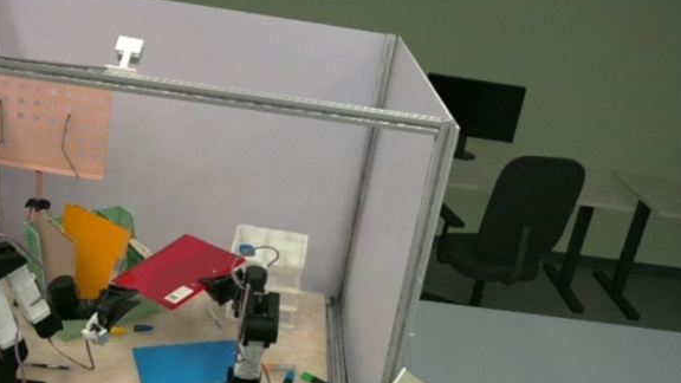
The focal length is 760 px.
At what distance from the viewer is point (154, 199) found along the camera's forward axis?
2.605 meters

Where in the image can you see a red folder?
[170,277]

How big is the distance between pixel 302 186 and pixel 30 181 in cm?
92.4

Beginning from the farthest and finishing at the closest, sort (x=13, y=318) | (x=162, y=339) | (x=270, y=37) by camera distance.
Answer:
1. (x=270, y=37)
2. (x=162, y=339)
3. (x=13, y=318)

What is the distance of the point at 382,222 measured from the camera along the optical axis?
86.28 inches

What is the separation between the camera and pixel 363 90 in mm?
2511

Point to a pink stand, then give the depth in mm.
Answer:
(40, 153), 2209 mm

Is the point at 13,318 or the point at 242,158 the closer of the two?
the point at 13,318

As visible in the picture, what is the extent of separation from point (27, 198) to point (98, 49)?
587mm

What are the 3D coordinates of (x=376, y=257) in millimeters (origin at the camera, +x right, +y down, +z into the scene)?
(104, 189, 2202)

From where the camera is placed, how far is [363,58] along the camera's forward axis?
97.38 inches

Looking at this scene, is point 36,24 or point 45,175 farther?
point 45,175

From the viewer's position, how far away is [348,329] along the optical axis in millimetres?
2520

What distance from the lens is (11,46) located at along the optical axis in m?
2.399

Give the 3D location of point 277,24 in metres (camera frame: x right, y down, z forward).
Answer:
(-0.201, -0.530, 2.420)

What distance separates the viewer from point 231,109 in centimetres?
250.9

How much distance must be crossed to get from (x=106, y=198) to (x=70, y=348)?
61.5cm

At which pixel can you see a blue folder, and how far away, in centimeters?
(187, 370), 212.8 centimeters

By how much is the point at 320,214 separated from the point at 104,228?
0.756 metres

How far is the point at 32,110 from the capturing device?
7.119ft
